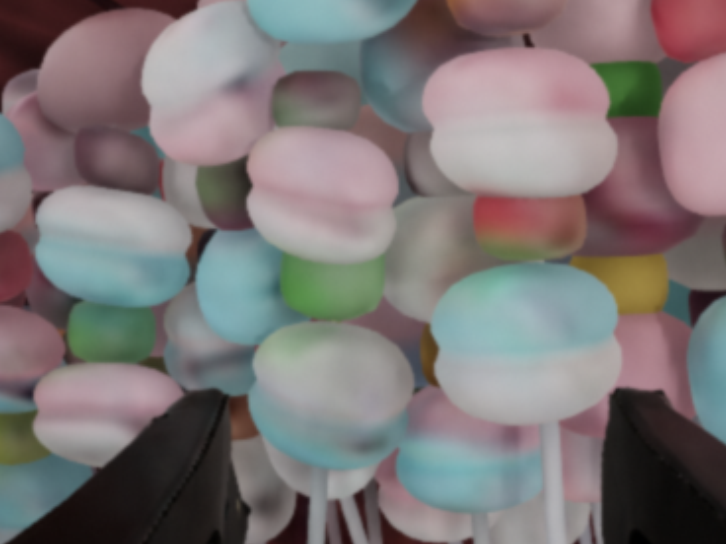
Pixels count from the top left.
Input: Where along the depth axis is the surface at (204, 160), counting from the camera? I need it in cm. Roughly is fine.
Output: roughly 17 cm
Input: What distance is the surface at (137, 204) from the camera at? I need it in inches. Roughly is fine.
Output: roughly 8 in
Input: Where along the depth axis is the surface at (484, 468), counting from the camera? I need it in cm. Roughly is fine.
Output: roughly 17 cm
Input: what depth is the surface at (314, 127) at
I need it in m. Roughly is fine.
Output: roughly 0.17 m
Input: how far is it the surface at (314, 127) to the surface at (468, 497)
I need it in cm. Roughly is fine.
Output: roughly 7 cm
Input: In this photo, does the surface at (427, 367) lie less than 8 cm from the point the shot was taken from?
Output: no
